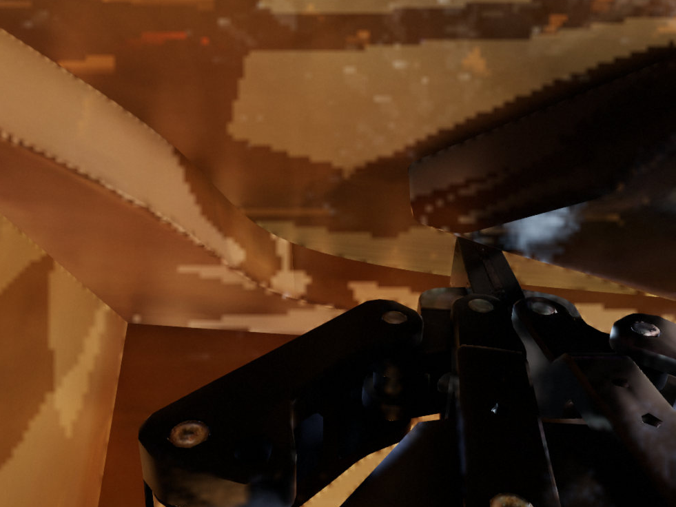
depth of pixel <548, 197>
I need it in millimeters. That's 116 millimeters.
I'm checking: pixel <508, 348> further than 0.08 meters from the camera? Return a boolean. true
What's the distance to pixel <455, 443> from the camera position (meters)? It's 0.091 meters away.
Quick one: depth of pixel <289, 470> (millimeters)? Looks like 83 millimeters.
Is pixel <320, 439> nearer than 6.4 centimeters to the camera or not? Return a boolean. false
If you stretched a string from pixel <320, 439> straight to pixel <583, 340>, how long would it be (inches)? ~2.0 inches
